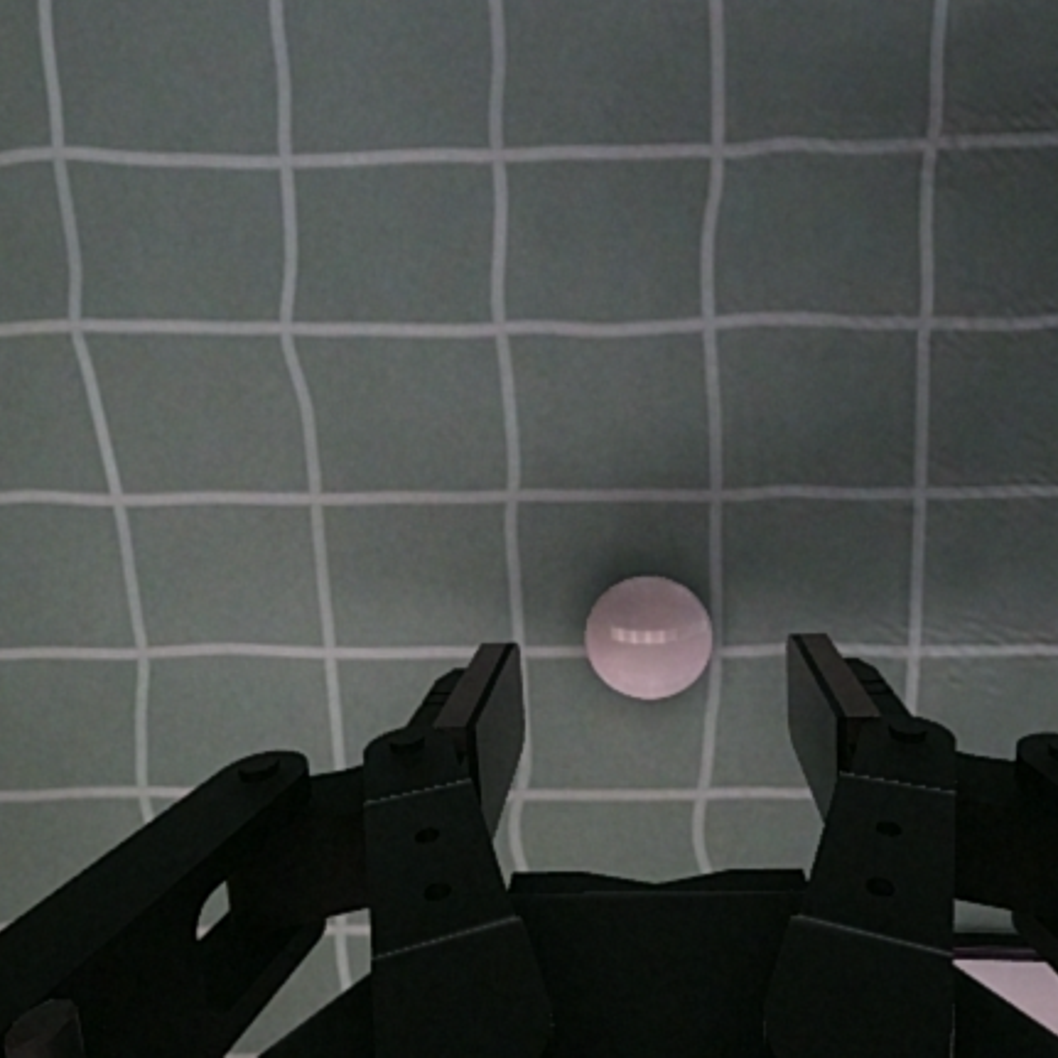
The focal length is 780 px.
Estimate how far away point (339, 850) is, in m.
0.102
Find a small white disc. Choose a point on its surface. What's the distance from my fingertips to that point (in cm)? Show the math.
Where the fingertips would meet: at (653, 693), depth ≈ 14.9 cm
Small white disc: at (627, 627), depth ≈ 17.6 cm
Forward = object depth − fingertip depth = 17.6 − 14.9 = 2.7 cm
Right of the fingertips ≈ -0.4 cm
Down from the fingertips ≈ -0.7 cm
Total distance = √(forward² + right² + down²) = √(2.7² + (-0.4)² + (-0.7)²) = 2.8 cm
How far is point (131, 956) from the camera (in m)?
0.076
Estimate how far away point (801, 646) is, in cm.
13.9
